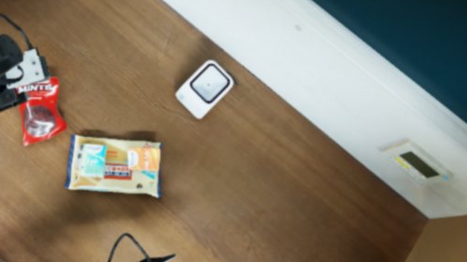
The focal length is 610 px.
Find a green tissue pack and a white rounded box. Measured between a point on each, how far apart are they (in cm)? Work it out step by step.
Green tissue pack: at (97, 155), depth ≈ 139.4 cm
White rounded box: at (209, 73), depth ≈ 151.0 cm
Gap in the image plane ≈ 31.7 cm
Depth gap = 151.0 - 139.4 = 11.6 cm
Total distance = √(gap in the image plane² + depth gap²) = √(31.7² + 11.6²) = 33.8 cm
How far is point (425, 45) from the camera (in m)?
1.129
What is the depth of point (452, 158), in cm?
127.8
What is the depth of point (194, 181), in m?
1.470
